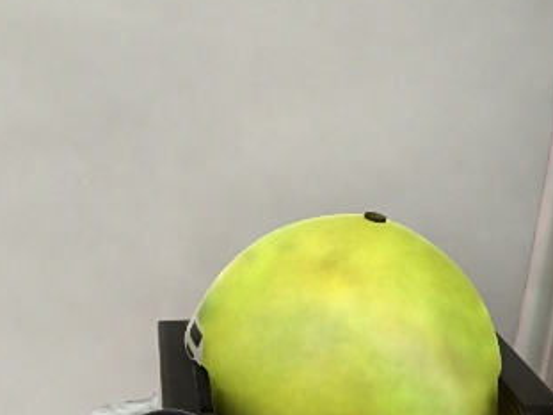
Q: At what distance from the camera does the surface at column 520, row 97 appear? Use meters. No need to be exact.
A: 0.21 m
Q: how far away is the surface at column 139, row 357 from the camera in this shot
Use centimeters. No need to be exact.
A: 24 cm
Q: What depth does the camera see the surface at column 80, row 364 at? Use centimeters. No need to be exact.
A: 24 cm
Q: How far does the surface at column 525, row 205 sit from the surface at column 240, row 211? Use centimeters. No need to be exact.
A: 7 cm
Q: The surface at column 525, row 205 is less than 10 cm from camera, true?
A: no
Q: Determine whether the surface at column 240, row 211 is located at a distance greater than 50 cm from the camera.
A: no
